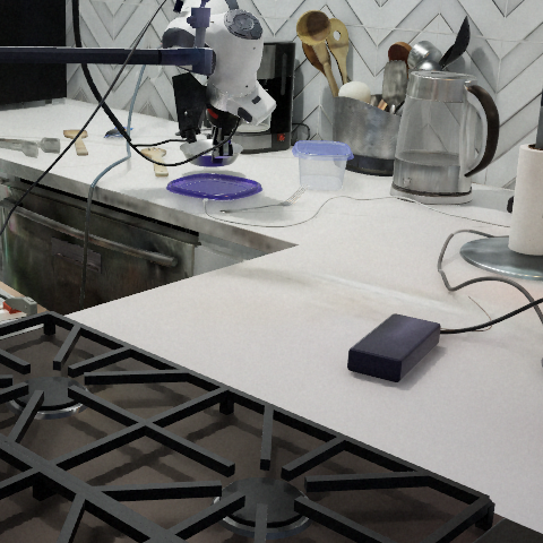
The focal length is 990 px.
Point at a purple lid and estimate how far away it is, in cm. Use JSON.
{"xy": [247, 187], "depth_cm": 196.7}
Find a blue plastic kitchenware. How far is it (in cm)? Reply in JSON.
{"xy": [315, 146], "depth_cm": 203.4}
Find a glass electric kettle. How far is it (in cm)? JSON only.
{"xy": [433, 147], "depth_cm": 185.3}
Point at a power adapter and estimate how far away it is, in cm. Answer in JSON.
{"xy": [412, 339], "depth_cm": 115.4}
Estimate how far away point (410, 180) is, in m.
1.892
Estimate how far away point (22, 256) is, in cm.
219.5
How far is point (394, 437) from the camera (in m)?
0.983
